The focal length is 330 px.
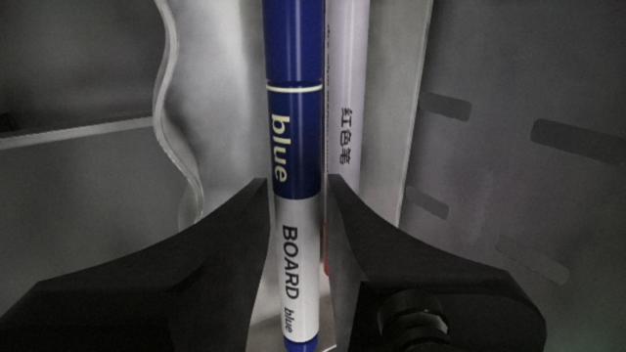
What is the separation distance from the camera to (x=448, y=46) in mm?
108

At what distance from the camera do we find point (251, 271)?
8.8 centimetres

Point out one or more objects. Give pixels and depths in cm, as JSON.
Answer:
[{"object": "blue marker", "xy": [297, 217], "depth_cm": 10.3}]

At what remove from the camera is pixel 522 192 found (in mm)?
100

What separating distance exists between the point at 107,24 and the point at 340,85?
606 mm

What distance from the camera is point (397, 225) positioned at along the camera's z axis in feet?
0.472

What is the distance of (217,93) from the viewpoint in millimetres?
112

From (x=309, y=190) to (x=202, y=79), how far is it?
0.170 feet

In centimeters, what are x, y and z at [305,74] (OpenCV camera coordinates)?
(-0.2, -2.6, 8.4)

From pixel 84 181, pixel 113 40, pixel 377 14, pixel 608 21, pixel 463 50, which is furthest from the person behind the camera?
pixel 84 181

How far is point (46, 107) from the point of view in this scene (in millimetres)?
550

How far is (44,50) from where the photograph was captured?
0.521 m

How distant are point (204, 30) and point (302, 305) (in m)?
0.099

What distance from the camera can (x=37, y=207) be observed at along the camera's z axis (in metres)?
0.598

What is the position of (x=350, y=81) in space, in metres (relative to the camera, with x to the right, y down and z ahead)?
(0.014, -0.034, 0.117)

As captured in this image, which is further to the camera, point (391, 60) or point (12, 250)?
point (12, 250)

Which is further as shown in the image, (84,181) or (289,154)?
(84,181)

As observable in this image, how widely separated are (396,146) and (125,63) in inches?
24.35
